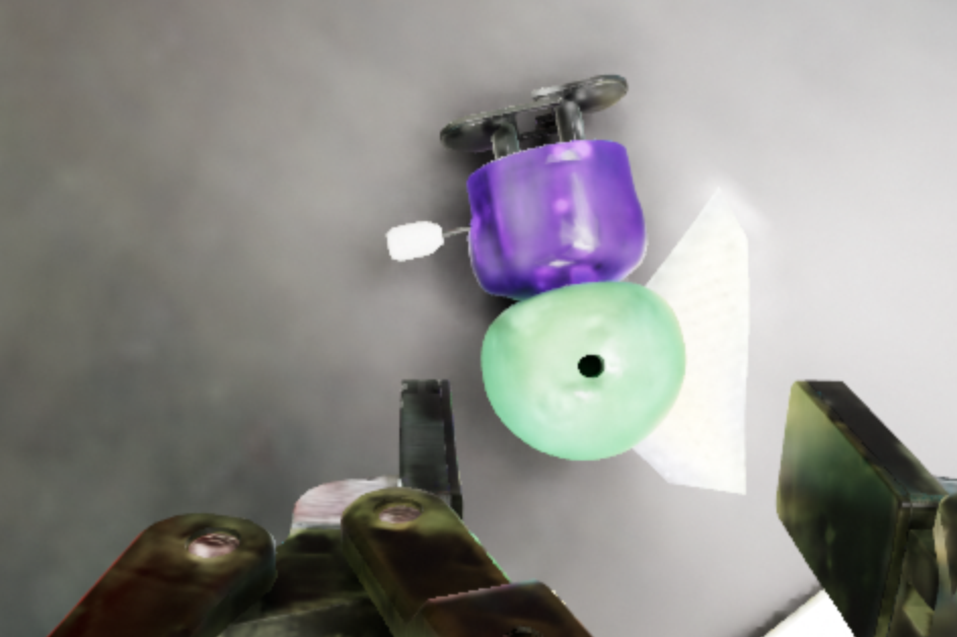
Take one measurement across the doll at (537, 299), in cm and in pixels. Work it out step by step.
Physical size ~ 6.1 cm
Edge pixels: (495, 109), (573, 460)
Size in pixels = sqrt((573 - 495)**2 + (460 - 109)**2) = 360 px
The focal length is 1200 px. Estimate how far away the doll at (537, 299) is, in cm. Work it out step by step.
Depth = focal length * physical size / size in pixels = 1200 * 6.1 / 360 = 20.3 cm
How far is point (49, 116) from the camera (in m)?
0.218
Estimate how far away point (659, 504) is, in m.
0.220
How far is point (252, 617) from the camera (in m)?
0.115
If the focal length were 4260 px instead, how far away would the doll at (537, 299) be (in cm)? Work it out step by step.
Depth = focal length * physical size / size in pixels = 4260 * 6.1 / 360 = 72.2 cm
